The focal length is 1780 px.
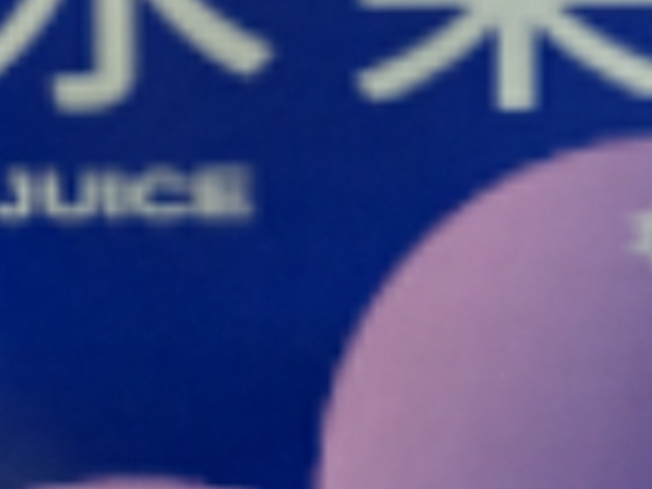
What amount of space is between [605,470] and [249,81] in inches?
1.12

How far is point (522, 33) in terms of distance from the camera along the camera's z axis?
96 millimetres

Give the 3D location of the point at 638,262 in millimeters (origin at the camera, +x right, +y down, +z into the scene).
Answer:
(17, 1, 95)

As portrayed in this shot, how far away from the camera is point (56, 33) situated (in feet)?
0.32

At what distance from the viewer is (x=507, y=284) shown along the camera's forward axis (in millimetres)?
95

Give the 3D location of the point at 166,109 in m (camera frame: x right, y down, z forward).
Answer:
(-0.009, -0.007, 0.098)

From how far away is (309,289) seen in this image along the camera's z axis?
0.316 feet

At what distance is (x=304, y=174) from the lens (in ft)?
0.32

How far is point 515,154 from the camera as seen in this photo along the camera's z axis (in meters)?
0.10

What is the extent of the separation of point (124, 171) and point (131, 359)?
0.01 meters

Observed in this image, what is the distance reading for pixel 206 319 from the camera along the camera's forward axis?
0.317 feet

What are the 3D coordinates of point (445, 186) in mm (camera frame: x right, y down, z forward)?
(6, -3, 96)

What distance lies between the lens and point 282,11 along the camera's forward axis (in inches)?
3.84

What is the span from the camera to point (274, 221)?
0.317 feet
